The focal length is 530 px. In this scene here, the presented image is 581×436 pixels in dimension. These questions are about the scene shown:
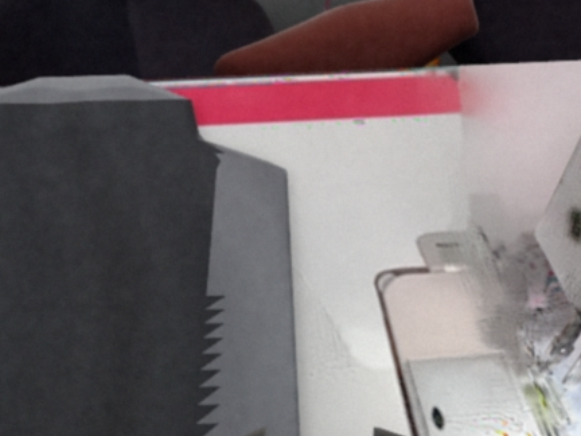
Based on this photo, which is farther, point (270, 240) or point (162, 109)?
point (162, 109)

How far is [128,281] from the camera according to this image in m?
0.31

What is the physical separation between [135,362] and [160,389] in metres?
0.02

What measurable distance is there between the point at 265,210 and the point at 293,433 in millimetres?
151

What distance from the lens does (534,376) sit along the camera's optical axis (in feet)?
0.90

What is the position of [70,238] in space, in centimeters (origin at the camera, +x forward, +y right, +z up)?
(33.8, -14.0, -1.3)

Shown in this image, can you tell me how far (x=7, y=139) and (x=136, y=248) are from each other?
0.16 metres

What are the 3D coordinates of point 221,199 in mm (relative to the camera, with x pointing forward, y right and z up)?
(363, -48, 12)

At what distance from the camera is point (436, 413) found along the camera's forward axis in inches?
10.33

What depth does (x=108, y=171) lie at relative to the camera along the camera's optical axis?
38.2 cm

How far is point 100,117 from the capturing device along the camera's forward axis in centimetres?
42.7

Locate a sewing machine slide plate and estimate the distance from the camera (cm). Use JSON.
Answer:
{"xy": [482, 433], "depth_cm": 25.6}

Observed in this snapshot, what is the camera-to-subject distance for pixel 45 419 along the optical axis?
254 mm

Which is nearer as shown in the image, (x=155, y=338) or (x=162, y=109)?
(x=155, y=338)

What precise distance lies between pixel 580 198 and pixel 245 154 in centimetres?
26.0

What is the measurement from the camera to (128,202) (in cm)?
35.9

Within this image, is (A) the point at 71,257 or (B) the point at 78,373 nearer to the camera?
(B) the point at 78,373

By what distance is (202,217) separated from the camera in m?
0.35
